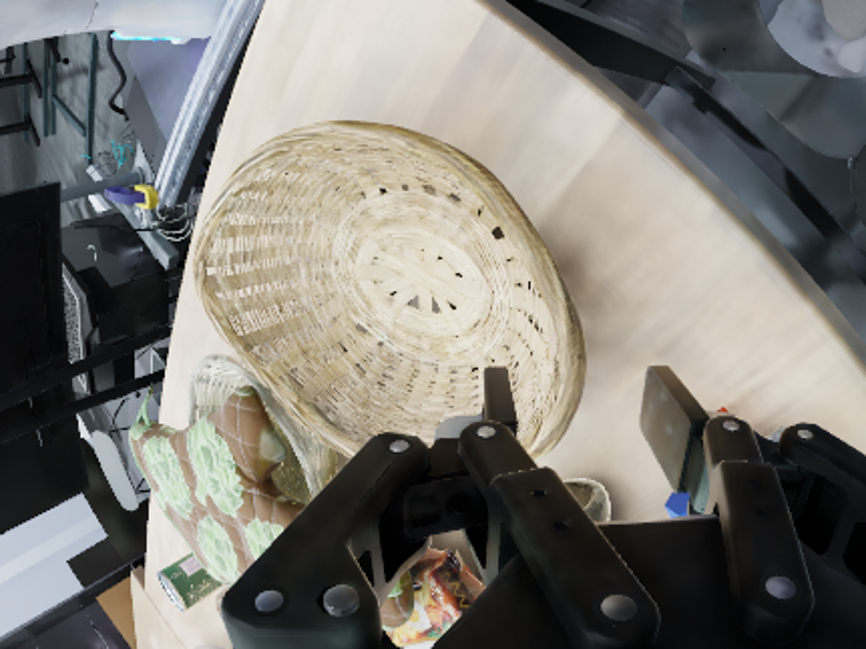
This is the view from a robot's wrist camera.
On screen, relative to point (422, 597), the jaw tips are higher.
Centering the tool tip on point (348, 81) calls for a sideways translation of 10 cm to the left.
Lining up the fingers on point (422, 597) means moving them 6 cm to the left and 20 cm down.
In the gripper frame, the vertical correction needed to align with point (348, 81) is 11 cm up.
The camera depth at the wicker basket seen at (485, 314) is 28 cm.
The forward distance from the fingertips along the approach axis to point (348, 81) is 16 cm.
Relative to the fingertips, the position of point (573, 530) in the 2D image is lower.
